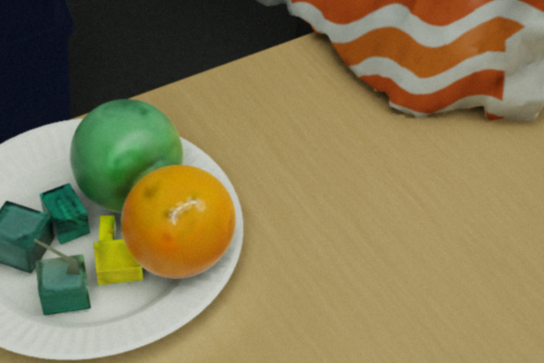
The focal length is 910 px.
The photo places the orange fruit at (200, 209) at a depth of 0.604 metres.
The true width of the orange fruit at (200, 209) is 0.078 metres.
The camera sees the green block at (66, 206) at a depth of 0.668 metres.
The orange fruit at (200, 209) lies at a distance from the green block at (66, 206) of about 0.119 metres.
